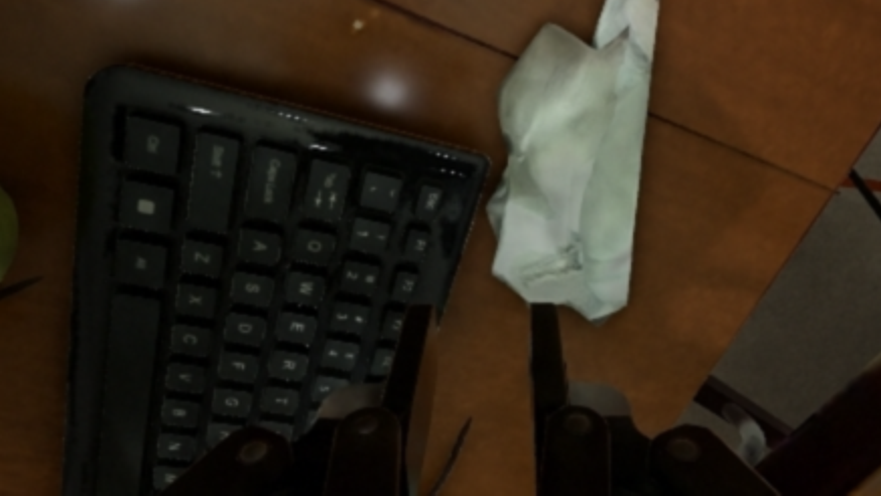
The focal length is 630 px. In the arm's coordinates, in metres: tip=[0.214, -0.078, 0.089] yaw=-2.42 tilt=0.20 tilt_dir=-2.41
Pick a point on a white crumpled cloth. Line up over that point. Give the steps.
White crumpled cloth: pixel (557, 142)
Spot straight below the gripper: (446, 192)
Offset right in the picture ≈ 0.048 m
Offset up in the picture ≈ 0.010 m
Picture right, in the arm's axes = (cos(yaw), sin(yaw)) = (cos(-2.42), sin(-2.42)) = (-0.751, -0.661)
Picture up, in the arm's axes = (-sin(yaw), cos(yaw)) = (0.661, -0.751)
Move = offset right × picture right + offset up × picture up = 0.048 × (-0.751, -0.661) + 0.010 × (0.661, -0.751) = (-0.029, -0.039) m
New position = tip + move = (0.214, -0.078) + (-0.029, -0.039) = (0.185, -0.117) m
Distance to move = √((-0.029)² + (-0.039)²) = 0.049 m
Already lined up (within 0.02 m)? 0.049 ≥ 0.02, so no
